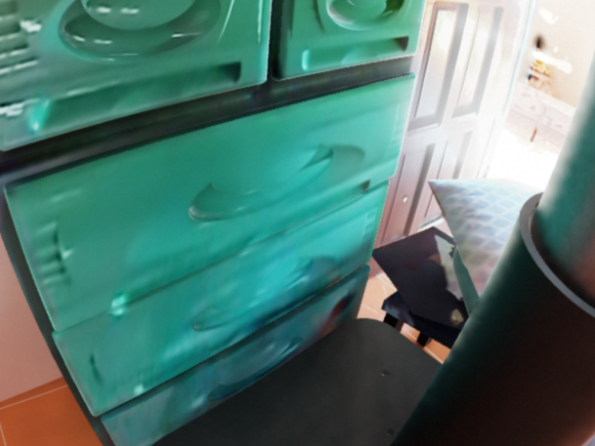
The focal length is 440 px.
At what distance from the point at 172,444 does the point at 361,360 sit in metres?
0.374

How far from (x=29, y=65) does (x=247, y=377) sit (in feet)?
2.159

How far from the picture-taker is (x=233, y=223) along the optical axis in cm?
53.8

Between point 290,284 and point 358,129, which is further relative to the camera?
point 290,284

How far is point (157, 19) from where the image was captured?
333mm

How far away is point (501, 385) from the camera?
0.884 ft

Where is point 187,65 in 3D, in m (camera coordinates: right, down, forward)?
(-0.102, -0.143, 0.379)

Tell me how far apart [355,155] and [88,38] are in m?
0.423

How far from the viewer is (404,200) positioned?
141.8cm

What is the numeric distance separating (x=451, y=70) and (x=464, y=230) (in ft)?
2.095

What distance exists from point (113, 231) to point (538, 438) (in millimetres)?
416

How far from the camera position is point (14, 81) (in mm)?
276

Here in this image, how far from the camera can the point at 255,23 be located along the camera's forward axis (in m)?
0.404

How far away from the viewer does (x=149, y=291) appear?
499 millimetres

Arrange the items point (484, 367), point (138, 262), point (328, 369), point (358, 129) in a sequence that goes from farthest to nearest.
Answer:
point (328, 369) → point (358, 129) → point (138, 262) → point (484, 367)

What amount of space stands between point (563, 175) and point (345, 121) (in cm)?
38.9

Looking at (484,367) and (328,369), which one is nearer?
(484,367)

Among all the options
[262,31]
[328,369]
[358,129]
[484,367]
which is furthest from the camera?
[328,369]

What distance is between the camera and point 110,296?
0.460m

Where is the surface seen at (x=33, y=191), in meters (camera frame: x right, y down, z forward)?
(-0.228, -0.022, 0.336)

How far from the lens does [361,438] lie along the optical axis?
674 mm

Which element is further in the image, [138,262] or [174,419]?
[174,419]

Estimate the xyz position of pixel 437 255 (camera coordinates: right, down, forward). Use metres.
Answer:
(0.335, 0.081, 1.030)
